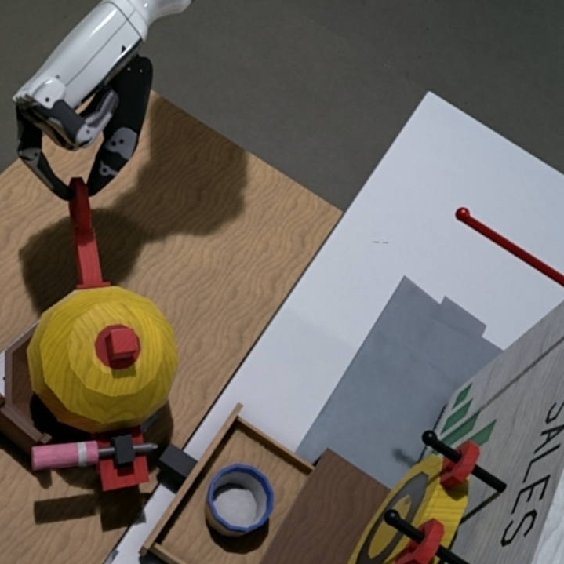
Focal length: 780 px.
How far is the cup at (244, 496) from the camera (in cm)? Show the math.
Physical size: about 5.2 cm
Edge pixels: (204, 513), (270, 486)
Size in the image = sqrt((270 - 204)^2 + (513 - 486)^2) = 71 px
Depth = focal length * physical size / size in the image = 780 * 5.2 / 71 = 57.1 cm
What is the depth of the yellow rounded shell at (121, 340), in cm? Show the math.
Physical size: about 9.6 cm
Edge pixels: (40, 320), (177, 355)
Size in the image = sqrt((177 - 40)^2 + (355 - 320)^2) = 141 px
Depth = focal length * physical size / size in the image = 780 * 9.6 / 141 = 53.1 cm
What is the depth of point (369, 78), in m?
2.054
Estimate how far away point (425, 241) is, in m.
0.786
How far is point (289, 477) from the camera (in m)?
0.609
